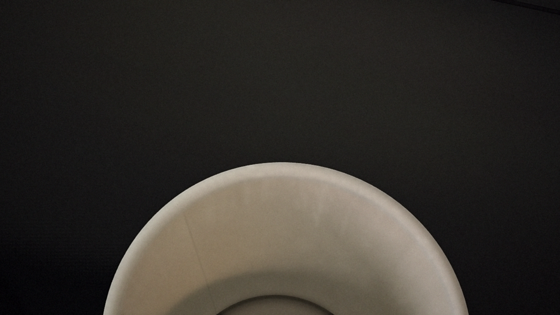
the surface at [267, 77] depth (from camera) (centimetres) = 50.3
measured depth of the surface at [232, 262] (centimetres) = 43.4
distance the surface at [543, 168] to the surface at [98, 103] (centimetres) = 14.4
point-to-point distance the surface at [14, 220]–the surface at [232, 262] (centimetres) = 8.8
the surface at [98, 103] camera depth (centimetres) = 49.8
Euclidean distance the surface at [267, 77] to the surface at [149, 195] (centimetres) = 5.4
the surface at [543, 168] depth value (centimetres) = 49.9
